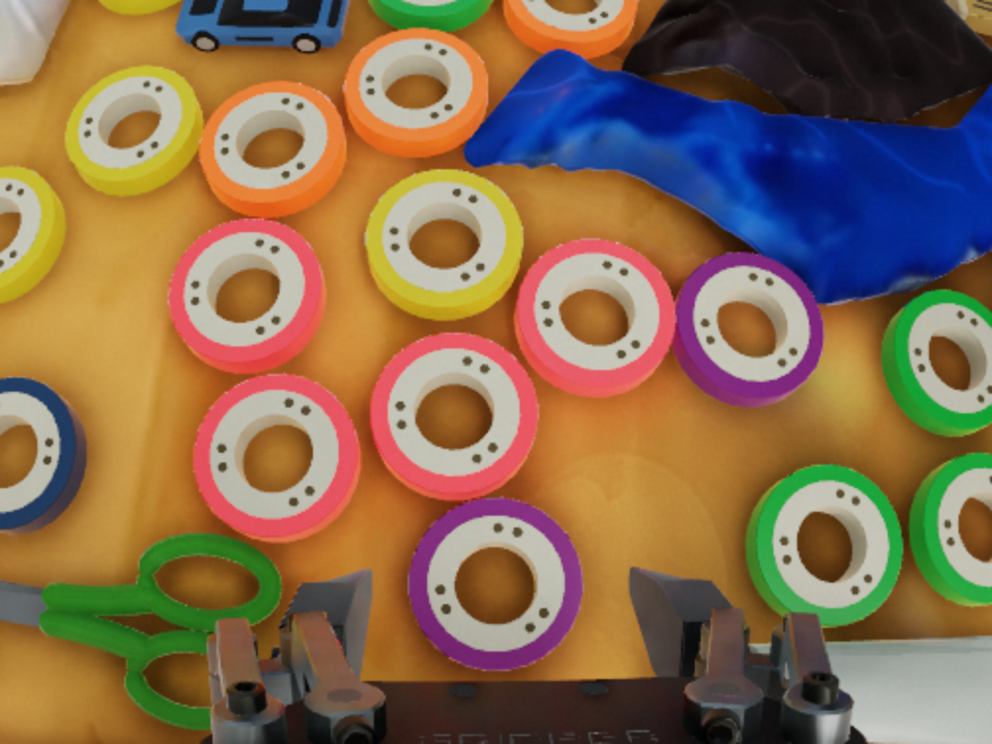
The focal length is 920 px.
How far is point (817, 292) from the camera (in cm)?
30.5
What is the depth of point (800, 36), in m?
0.315
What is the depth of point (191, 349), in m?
0.294
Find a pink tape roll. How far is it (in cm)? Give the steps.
Pixel: (567, 278)
Opposite edges: (514, 318), (675, 318)
Size in pixels = 675 - 514 = 161 px
Physical size: about 5.3 cm
Depth = focal length * physical size / size in pixels = 920 * 5.3 / 161 = 30.3 cm
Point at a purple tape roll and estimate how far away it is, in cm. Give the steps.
Pixel: (439, 571)
Opposite edges: (409, 584), (582, 584)
Size in pixels = 582 - 409 = 173 px
Physical size: about 5.2 cm
Depth = focal length * physical size / size in pixels = 920 * 5.2 / 173 = 27.7 cm
